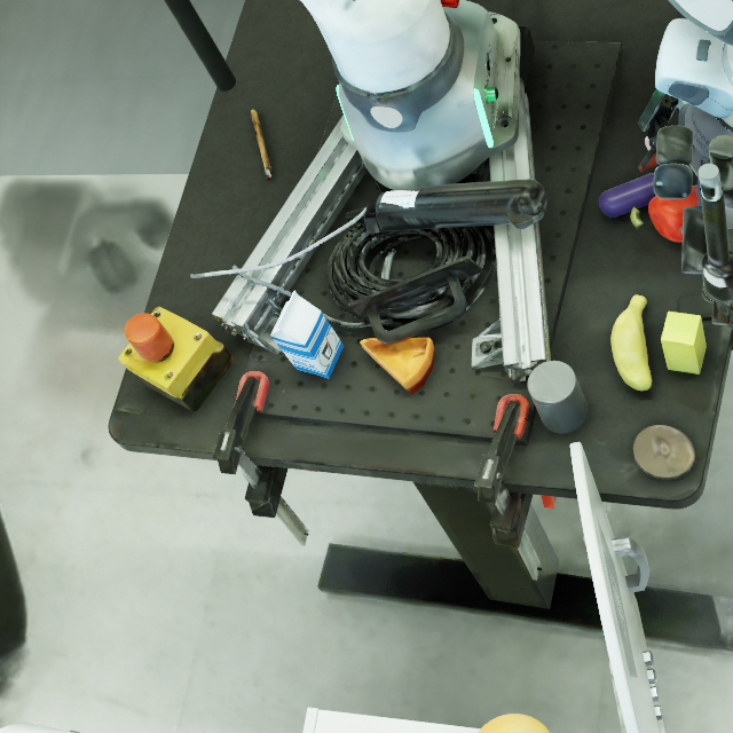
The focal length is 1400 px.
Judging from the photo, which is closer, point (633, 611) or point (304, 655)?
point (633, 611)

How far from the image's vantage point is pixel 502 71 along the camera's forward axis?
4.640 feet

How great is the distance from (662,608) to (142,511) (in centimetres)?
82.9

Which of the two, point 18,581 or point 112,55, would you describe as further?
point 112,55

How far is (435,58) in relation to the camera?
126.5 centimetres

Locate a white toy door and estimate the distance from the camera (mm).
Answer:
(608, 559), 1154 mm

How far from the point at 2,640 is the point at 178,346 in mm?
984

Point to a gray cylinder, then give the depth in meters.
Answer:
(558, 393), 1.243 meters

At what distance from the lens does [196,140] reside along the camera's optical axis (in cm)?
253.8

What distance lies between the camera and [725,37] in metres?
1.070

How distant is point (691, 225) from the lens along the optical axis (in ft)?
3.597

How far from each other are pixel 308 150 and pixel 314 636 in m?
0.805

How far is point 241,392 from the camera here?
1.371 m

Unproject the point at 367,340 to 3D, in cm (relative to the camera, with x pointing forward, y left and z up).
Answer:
(136.1, -0.1, 2.5)

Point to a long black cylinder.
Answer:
[479, 209]

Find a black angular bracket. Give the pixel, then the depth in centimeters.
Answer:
[362, 308], 135.1 centimeters

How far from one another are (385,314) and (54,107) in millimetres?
1503

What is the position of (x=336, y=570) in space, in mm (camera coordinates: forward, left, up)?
(2044, 44, -299)

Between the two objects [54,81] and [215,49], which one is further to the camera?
[54,81]

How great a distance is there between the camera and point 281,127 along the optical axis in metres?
1.566

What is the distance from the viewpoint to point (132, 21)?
8.935 ft

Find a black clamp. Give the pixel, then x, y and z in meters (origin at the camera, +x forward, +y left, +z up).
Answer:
(513, 416), at (1.287, -0.135, -0.046)
